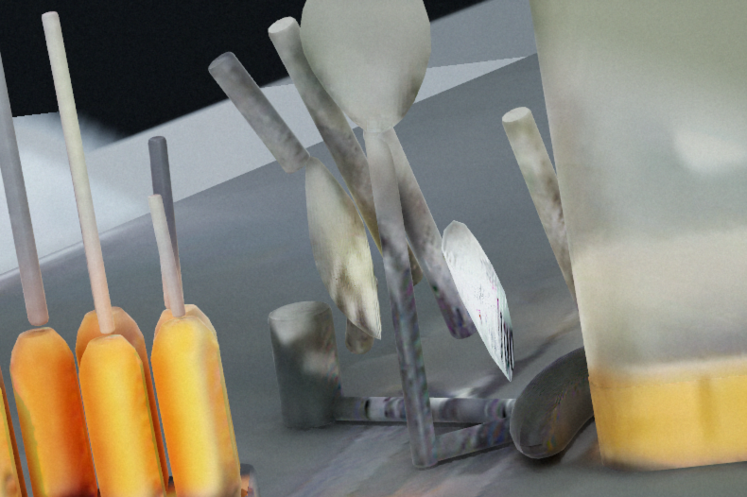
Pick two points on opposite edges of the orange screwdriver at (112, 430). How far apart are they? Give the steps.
Real size ~ 1.2 cm
Edges: (88, 435), (153, 424)
Size in pixels = sqrt((153 - 88)**2 + (435 - 424)**2) = 66 px
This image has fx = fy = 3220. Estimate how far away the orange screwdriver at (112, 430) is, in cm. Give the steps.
Distance from the camera = focal length * real size / size in pixels = 3220 * 1.2 / 66 = 58.5 cm
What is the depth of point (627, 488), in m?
0.70
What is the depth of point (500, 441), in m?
0.74
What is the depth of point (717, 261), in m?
0.69
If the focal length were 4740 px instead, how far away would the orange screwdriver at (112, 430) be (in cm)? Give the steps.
Distance from the camera = focal length * real size / size in pixels = 4740 * 1.2 / 66 = 86.2 cm
